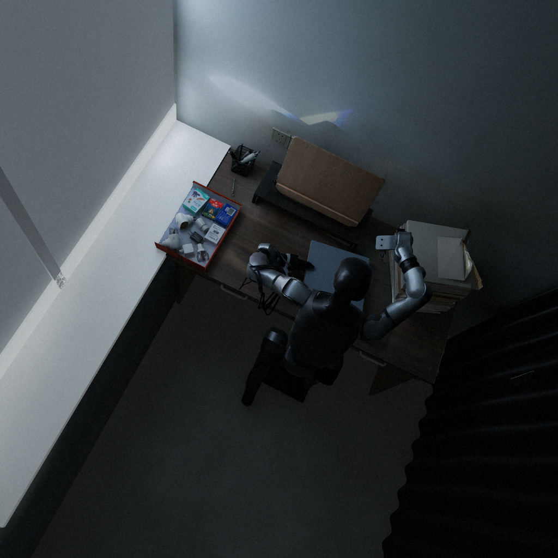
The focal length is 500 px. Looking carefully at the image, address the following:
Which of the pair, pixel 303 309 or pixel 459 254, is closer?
pixel 303 309

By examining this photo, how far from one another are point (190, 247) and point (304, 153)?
1.839 feet

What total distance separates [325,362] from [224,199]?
78.1cm

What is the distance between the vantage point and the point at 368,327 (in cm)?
159.4

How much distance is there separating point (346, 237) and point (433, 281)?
0.39 meters

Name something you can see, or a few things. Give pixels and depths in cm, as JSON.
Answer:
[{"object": "wooden book stand", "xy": [300, 175], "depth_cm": 196.4}, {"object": "monitor stand", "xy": [332, 228], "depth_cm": 203.8}]

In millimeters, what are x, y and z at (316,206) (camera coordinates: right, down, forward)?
(152, -292, 2029)

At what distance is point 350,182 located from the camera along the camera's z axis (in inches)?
75.15

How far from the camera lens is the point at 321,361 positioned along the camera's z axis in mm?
1754

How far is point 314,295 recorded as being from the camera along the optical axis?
63.76 inches

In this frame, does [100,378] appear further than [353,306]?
Yes

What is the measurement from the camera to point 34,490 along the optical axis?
1.70 meters

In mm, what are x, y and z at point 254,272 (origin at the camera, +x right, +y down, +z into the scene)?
(-83, -21, 1699)

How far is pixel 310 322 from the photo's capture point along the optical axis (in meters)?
1.61

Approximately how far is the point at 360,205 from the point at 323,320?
59.0 centimetres

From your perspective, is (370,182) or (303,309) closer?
(303,309)

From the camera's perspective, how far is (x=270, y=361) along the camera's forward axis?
2267mm

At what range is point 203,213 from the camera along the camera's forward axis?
2018mm
